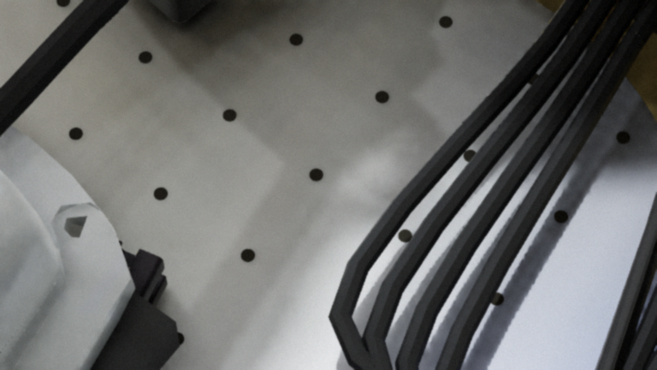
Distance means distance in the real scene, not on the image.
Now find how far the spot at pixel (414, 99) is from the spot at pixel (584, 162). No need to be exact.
7 cm
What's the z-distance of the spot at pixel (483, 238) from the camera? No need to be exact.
73 cm
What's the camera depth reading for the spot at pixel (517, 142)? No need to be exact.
78 cm
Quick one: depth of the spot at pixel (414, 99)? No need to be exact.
79 cm
